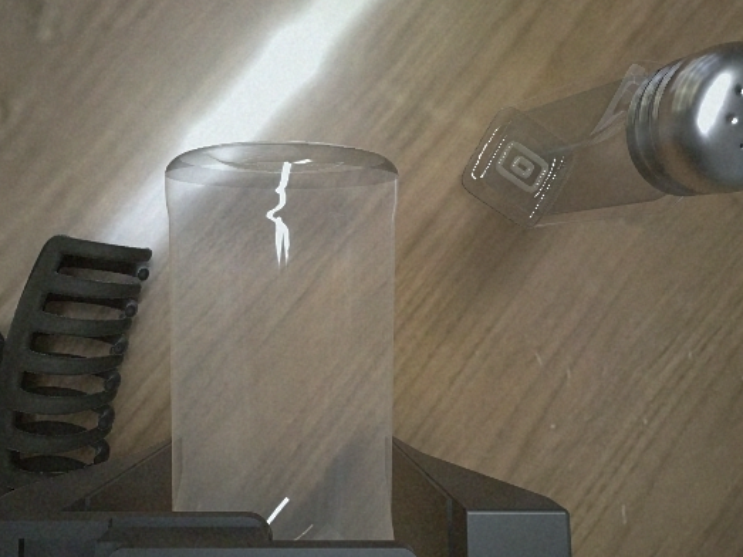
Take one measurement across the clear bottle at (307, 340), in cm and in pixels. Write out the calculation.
Physical size ~ 6.3 cm
Edges: (170, 340), (393, 340)
Size in pixels = 393 - 170 = 223 px
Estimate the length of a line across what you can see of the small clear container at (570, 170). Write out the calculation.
Physical size ~ 4.5 cm
Edges: (558, 86), (578, 222)
Size in pixels = sqrt((578 - 558)**2 + (222 - 86)**2) = 137 px
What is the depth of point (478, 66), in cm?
21.2
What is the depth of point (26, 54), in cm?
18.4
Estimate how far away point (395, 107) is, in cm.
20.7
